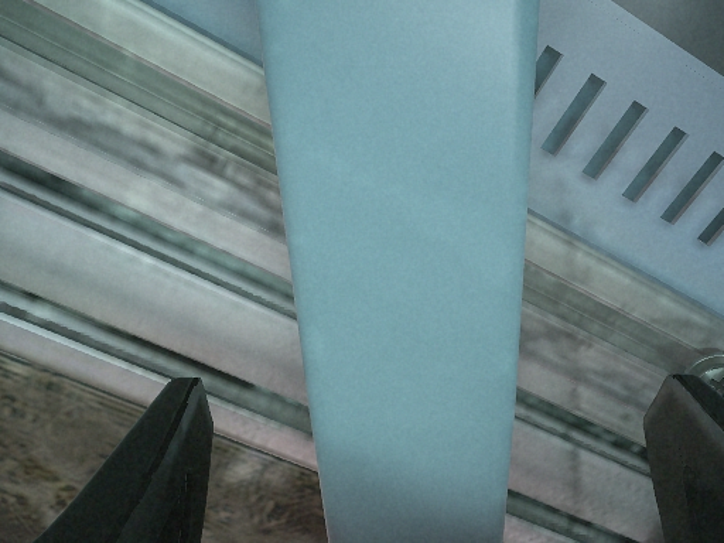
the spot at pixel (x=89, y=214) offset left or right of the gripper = 7.4 centimeters to the left
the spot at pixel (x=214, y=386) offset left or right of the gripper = 5.1 centimeters to the left
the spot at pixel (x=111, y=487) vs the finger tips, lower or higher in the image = lower
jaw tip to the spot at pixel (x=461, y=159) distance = 4.7 centimeters
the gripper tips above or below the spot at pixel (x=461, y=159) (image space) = below
